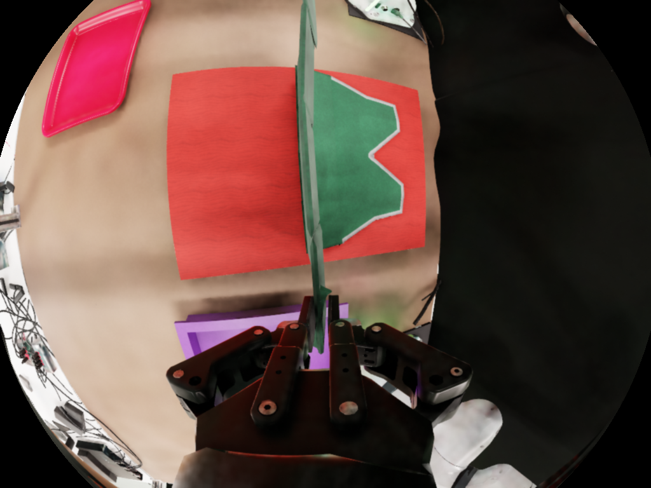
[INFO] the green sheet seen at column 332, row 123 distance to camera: 0.37 m
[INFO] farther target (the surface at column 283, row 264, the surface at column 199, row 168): The surface at column 283, row 264
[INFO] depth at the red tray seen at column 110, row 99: 0.27 m
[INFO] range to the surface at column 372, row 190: 0.42 m
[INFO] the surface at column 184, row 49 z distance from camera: 0.30 m
